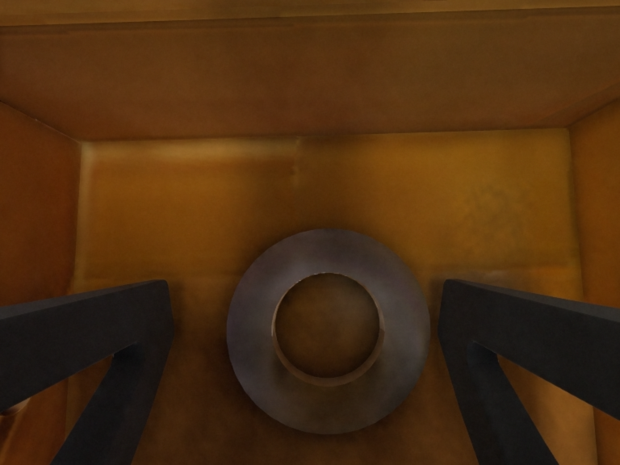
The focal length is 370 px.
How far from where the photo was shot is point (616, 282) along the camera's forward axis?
7.9cm

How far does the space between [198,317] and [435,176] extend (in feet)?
0.223

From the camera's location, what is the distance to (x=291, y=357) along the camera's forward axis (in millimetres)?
89

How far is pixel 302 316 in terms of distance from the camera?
90 mm

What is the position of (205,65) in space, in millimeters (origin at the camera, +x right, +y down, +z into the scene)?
(-17, -27, 61)

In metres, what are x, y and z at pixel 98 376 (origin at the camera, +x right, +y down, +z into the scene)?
(-0.051, 0.035, 0.089)

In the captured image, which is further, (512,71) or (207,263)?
(207,263)

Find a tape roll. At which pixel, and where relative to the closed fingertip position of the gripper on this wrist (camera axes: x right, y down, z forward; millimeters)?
(400, 301), offset (21, -1, 1)

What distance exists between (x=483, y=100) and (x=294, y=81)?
0.040 metres

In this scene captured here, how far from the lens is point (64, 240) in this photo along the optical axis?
0.088 meters

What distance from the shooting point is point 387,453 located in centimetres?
8.6

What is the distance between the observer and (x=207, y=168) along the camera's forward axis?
9.3cm

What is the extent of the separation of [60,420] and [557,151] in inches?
5.37

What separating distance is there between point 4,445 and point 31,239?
0.040 meters

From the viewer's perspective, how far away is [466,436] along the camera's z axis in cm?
8.7

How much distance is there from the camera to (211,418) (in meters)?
0.087

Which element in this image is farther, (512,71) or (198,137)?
(198,137)

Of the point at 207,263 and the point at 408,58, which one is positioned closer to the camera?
the point at 408,58
